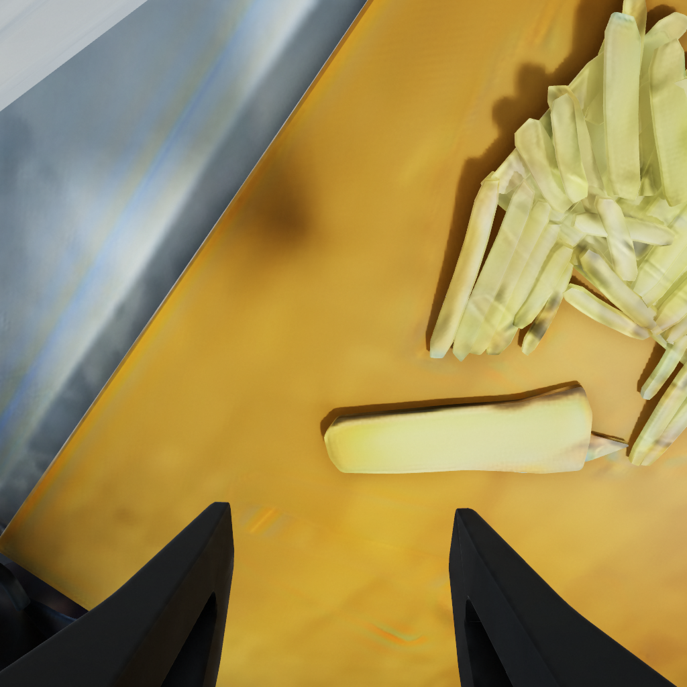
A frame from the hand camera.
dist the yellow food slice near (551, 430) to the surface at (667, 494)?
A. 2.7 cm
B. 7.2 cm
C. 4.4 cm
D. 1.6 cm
C
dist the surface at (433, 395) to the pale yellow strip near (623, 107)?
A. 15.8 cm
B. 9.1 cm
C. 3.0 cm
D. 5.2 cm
B
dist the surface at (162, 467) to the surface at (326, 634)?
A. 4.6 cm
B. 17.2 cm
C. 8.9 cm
C
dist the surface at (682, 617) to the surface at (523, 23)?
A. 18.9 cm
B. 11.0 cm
A
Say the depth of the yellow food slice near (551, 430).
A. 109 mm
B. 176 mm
B
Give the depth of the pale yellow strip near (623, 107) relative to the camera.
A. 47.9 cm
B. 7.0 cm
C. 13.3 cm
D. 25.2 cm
C
